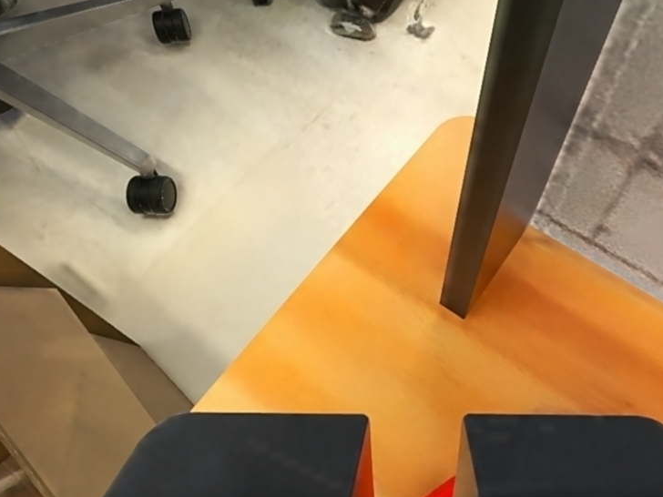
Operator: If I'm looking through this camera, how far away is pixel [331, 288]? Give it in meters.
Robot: About 0.211 m
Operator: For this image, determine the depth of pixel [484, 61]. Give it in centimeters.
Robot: About 102.2 cm
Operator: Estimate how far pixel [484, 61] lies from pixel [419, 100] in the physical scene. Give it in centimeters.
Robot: About 16.4 cm
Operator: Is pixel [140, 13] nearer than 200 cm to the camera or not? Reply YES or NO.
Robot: YES
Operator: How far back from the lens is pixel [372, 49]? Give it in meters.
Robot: About 1.068 m
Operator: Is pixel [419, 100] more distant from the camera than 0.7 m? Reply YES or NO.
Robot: YES
